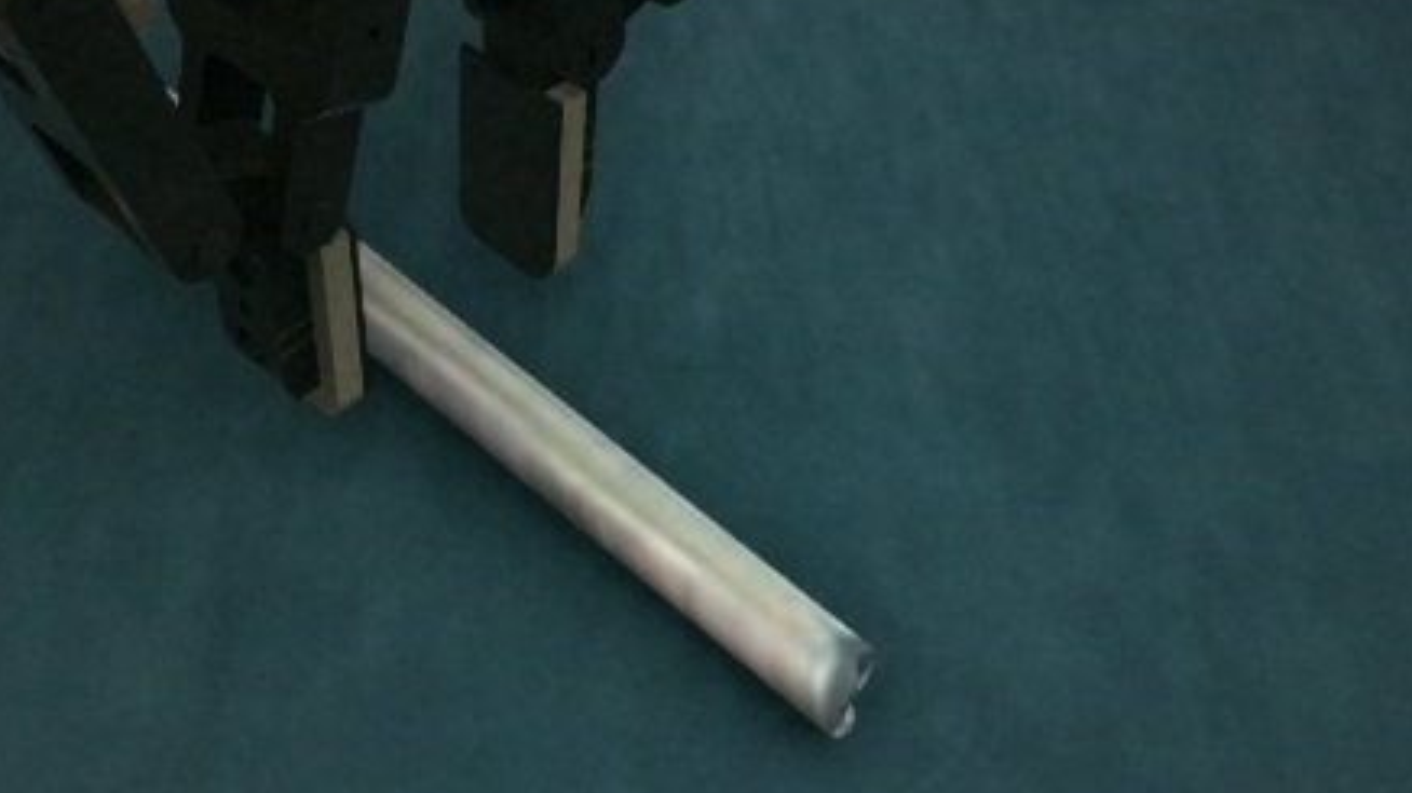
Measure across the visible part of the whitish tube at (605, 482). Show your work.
True size ~ 1.4 cm
Opposite edges: (573, 522), (627, 456)
Apparent size = sqrt((627 - 573)**2 + (522 - 456)**2) = 85 px
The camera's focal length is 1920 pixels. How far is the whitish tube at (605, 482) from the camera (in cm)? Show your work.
Distance from the camera = focal length * true size / apparent size = 1920 * 1.4 / 85 = 31.6 cm
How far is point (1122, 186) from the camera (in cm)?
37.6
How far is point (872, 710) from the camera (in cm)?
29.6
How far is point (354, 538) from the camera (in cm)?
31.4
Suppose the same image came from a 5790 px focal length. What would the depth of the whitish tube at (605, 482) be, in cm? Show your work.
Distance from the camera = focal length * true size / apparent size = 5790 * 1.4 / 85 = 95.4 cm
